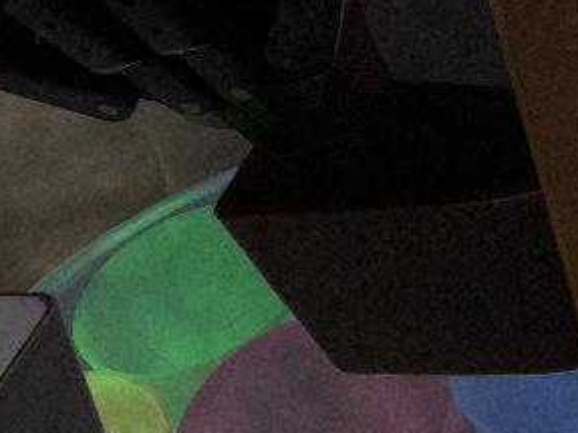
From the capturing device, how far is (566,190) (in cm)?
16.6

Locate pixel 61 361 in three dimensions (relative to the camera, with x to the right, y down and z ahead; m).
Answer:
(-0.048, 0.031, 0.281)

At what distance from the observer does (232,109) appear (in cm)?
29.4

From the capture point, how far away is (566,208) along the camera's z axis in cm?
16.8

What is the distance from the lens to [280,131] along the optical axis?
299mm

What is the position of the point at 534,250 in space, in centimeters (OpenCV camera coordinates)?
(4.9, 0.7, 25.8)

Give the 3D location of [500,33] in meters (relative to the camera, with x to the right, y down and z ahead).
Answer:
(0.025, -0.022, 0.155)

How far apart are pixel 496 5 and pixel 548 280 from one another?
4.80 inches

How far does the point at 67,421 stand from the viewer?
28.4cm

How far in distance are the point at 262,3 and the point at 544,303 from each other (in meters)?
0.087

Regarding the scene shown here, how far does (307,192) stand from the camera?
31.1 centimetres

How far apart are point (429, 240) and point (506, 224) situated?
0.017 metres

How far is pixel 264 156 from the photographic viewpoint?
0.298 metres

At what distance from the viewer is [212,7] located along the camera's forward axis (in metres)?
0.266

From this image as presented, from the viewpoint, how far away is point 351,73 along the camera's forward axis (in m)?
0.332
